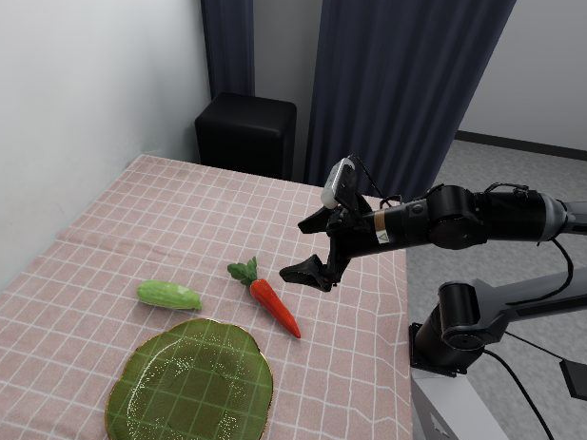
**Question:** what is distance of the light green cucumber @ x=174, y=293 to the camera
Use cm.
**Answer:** Roughly 63.2 cm.

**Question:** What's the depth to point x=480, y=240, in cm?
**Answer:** That's 38.6 cm.

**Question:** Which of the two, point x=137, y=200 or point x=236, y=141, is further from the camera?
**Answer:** Point x=236, y=141.

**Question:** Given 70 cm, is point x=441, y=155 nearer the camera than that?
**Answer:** no

